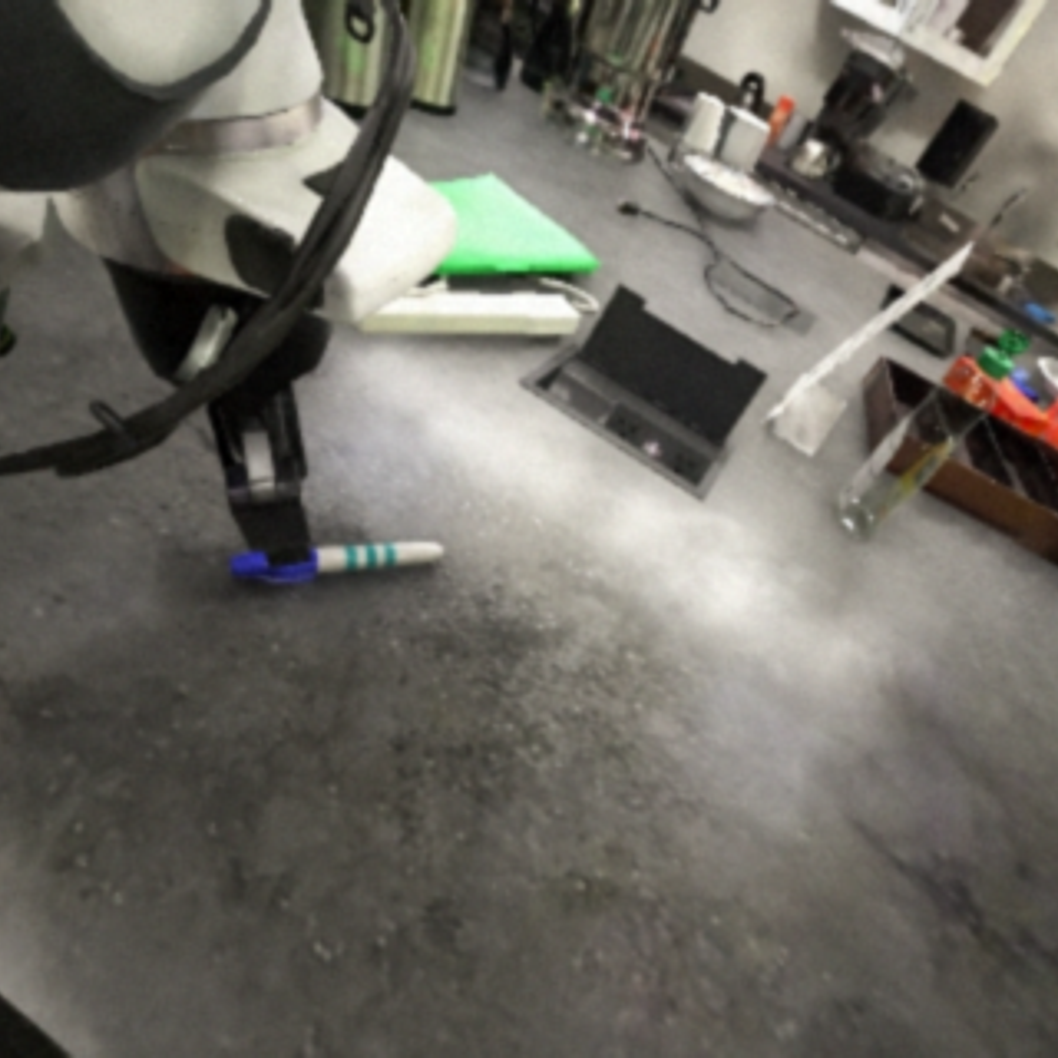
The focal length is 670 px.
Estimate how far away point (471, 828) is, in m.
0.374
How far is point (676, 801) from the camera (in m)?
0.433
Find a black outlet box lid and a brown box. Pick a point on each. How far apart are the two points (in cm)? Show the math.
Black outlet box lid: at (666, 355), depth ≈ 76.1 cm
Brown box: at (1036, 490), depth ≈ 95.8 cm
Difference in the image plane ≈ 57.4 cm
Depth difference = 95.8 − 76.1 = 19.7 cm
Total distance = √(difference in the image plane² + depth difference²) = √(57.4² + 19.7²) = 60.7 cm
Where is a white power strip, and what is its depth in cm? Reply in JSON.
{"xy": [530, 309], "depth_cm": 73.4}
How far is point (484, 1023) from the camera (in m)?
0.316
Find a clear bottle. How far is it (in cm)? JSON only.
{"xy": [884, 484], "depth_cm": 68.2}
